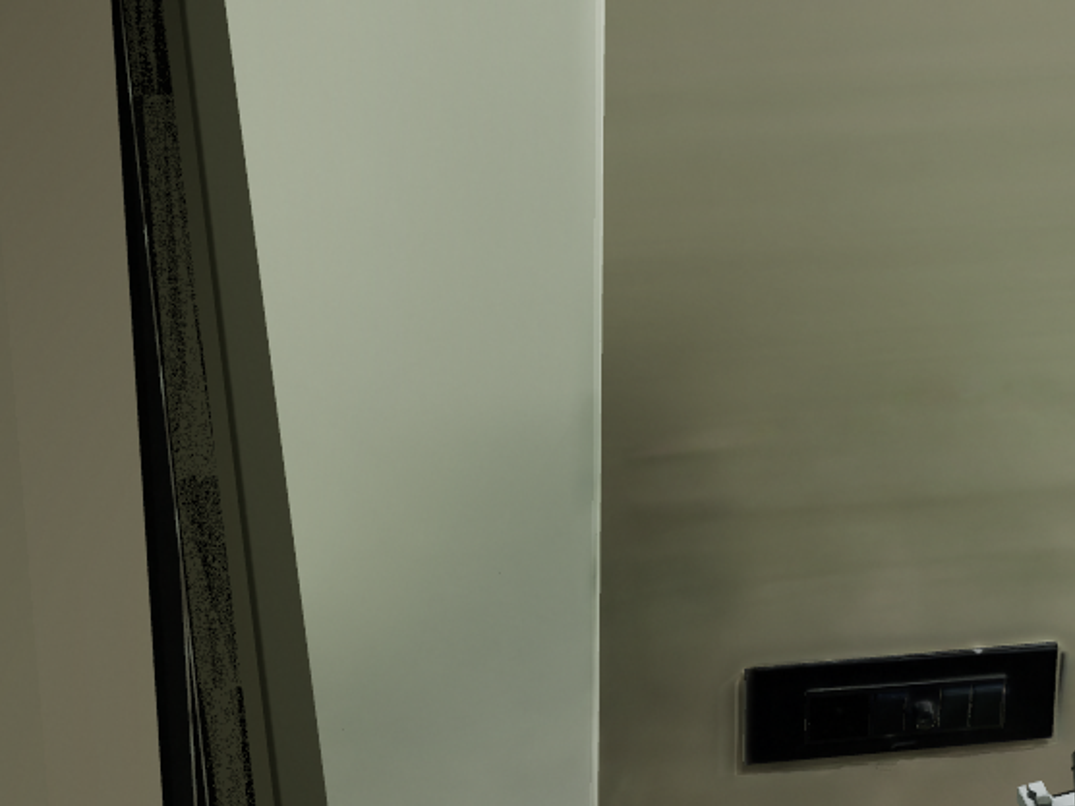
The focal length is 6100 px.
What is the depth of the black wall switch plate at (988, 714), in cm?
453.6
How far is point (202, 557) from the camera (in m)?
2.748
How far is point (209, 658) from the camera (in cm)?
270.3
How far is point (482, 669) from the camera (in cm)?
429.0
